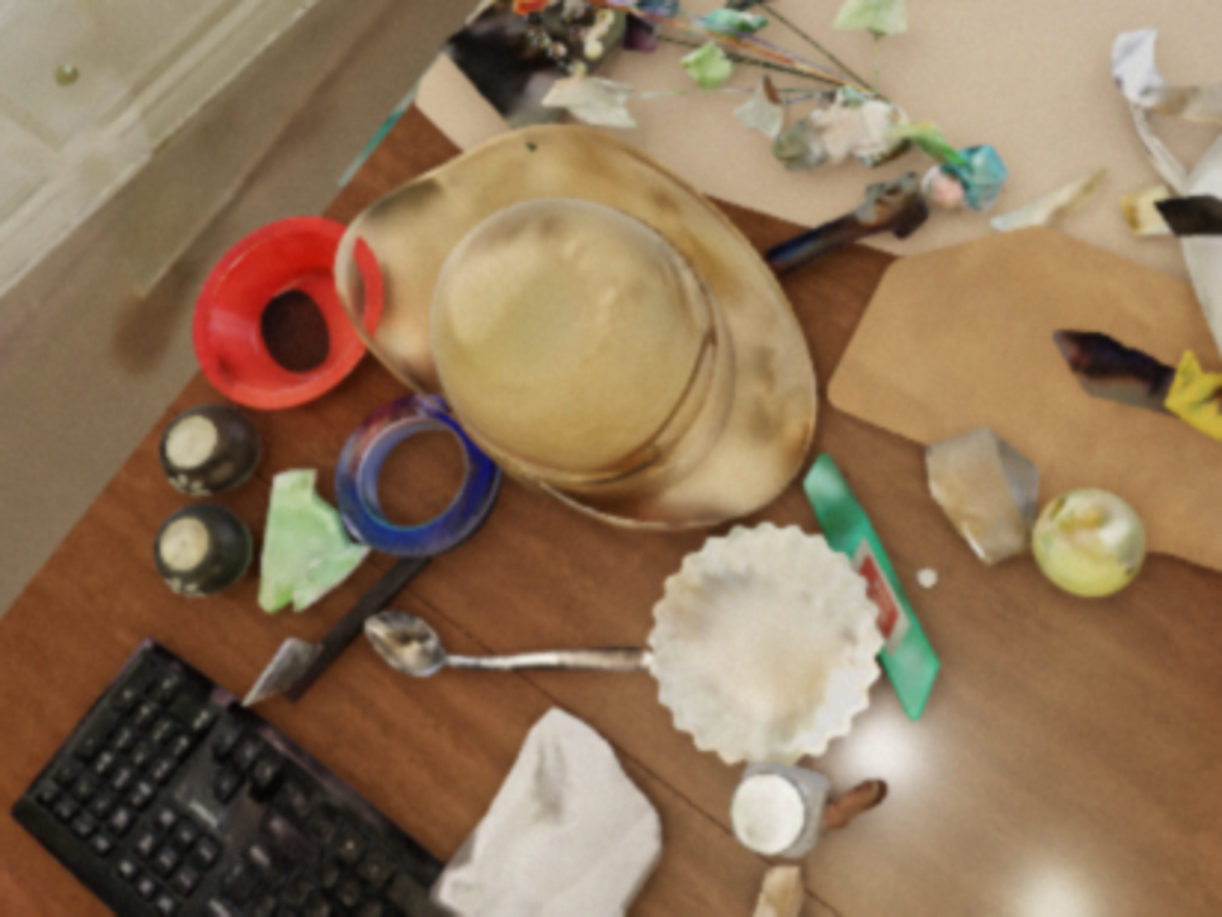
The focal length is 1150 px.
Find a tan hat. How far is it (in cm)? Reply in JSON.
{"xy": [671, 419], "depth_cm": 72.7}
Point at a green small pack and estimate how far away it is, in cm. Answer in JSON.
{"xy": [846, 529], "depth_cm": 74.6}
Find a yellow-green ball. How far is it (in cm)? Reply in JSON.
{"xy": [1075, 541], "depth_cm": 67.5}
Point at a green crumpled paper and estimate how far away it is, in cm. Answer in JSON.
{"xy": [312, 568], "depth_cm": 77.8}
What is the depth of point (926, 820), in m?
0.696
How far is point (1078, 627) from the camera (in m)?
0.716
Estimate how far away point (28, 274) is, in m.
1.958
